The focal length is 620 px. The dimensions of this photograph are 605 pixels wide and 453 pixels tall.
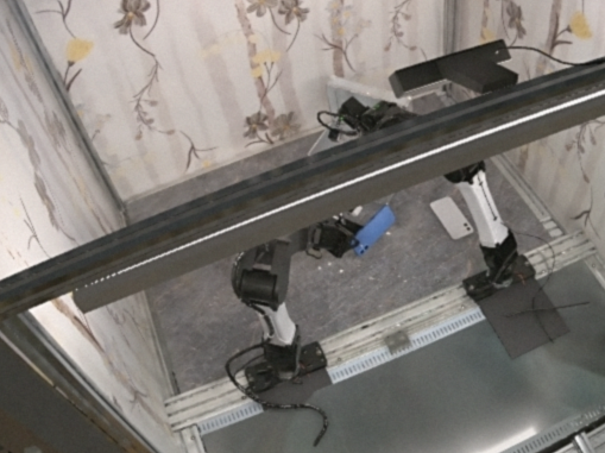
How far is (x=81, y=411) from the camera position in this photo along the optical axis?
84.4cm

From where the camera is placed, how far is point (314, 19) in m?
1.765

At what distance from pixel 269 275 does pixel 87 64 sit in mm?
837

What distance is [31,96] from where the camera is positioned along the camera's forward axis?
50.99 inches

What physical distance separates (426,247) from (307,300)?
0.362 metres

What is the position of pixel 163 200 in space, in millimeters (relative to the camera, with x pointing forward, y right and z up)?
(1910, -436, 85)

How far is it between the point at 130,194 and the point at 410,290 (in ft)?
3.132

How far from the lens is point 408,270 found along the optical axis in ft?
5.408

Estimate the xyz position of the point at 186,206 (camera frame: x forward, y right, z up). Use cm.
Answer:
(61.8, -11.8, 2.1)

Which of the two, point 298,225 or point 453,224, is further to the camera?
point 453,224

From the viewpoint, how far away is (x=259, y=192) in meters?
0.618

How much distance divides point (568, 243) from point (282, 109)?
0.971 meters

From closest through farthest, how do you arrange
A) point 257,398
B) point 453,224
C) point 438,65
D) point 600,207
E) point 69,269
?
point 69,269 < point 438,65 < point 257,398 < point 600,207 < point 453,224

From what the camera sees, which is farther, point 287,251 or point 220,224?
point 287,251

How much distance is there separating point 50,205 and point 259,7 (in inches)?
33.89

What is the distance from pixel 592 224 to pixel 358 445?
88.9 cm

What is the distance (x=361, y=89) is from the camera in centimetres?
170.7

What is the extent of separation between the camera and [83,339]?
1.016 metres

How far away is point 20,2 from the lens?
131.7 cm

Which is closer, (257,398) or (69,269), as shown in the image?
(69,269)

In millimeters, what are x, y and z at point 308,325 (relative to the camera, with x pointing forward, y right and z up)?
(1580, 16, -254)

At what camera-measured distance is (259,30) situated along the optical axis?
172.3cm

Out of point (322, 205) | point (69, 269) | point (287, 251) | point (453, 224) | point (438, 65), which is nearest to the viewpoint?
point (69, 269)
